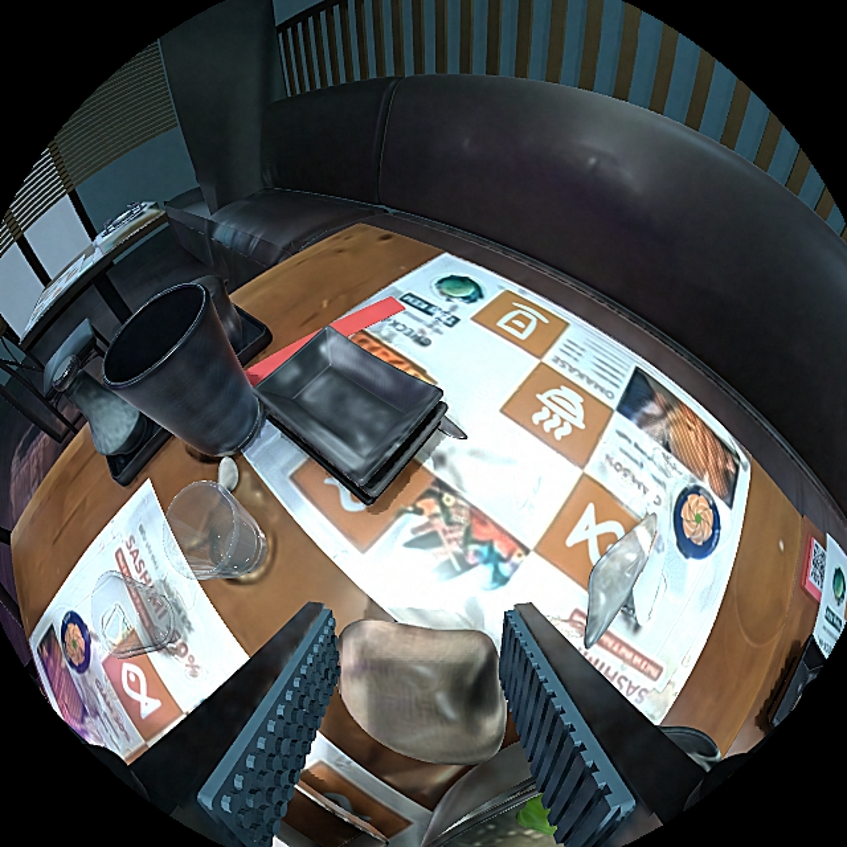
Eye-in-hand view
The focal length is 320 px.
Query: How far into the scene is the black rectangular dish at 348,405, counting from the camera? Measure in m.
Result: About 0.188 metres.
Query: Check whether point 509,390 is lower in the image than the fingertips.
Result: No.
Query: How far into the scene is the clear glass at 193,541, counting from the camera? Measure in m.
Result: About 0.147 metres.
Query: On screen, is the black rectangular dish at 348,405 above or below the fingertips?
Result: In the image, the black rectangular dish at 348,405 is above the fingertips.
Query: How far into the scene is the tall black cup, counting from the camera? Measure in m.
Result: About 0.150 metres.
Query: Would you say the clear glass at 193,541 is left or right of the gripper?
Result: Confirmed: left.
